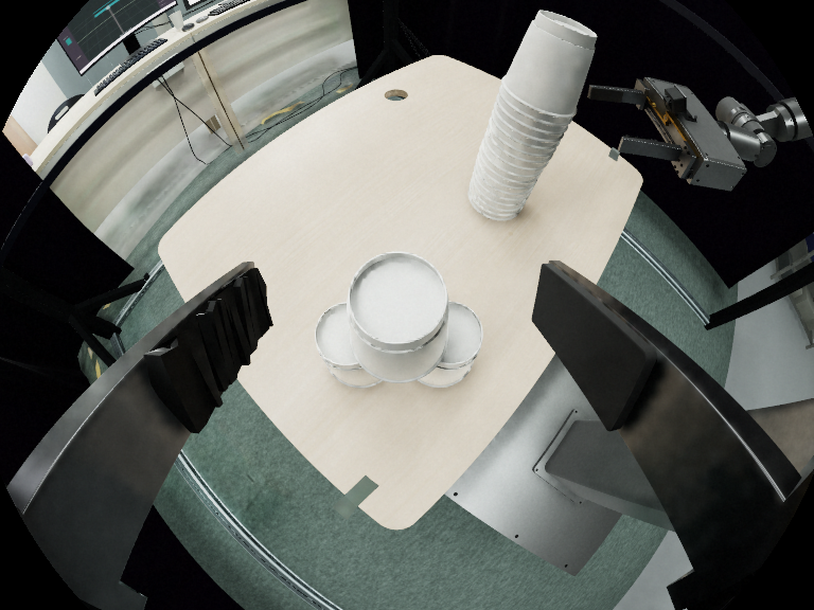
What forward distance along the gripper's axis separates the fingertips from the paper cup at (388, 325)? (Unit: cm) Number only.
7.7
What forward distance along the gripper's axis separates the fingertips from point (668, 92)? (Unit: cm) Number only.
19.0
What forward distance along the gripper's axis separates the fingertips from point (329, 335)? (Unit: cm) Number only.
15.6
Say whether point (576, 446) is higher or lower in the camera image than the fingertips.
lower
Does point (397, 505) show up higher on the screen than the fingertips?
no
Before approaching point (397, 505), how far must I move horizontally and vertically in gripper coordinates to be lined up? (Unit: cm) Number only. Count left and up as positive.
0.7, -30.3
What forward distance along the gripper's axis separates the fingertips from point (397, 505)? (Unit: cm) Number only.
8.7
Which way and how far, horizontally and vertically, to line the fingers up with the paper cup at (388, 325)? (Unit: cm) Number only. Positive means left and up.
0.8, -5.5
